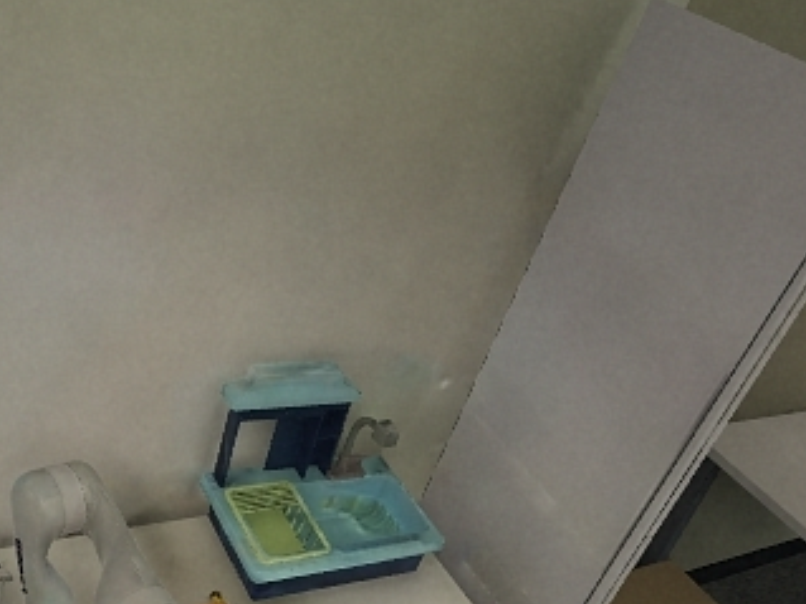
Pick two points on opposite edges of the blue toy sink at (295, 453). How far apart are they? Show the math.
Actual size ≈ 43.6 cm
Endpoints: (259, 364), (348, 583)
Size in the image = √((348 - 259)² + (583 - 364)²) = 236 px
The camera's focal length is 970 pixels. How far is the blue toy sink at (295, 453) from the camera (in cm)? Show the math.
Depth = focal length × actual size / size in the image = 970 × 43.6 / 236 = 179.2 cm
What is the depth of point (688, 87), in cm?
157.0
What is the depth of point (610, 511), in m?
1.672
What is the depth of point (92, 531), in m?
1.238
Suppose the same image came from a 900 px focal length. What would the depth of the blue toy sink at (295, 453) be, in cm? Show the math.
Depth = focal length × actual size / size in the image = 900 × 43.6 / 236 = 166.3 cm
